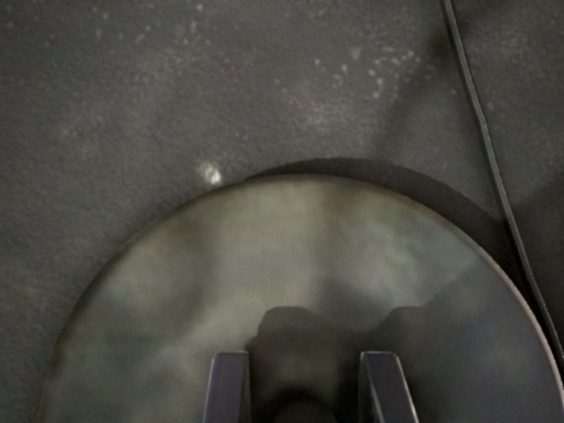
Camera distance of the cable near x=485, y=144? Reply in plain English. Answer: It's 149mm away.
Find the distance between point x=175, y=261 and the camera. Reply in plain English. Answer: Roughly 120mm.
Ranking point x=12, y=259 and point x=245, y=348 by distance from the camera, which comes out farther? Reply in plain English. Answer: The farther one is point x=12, y=259.
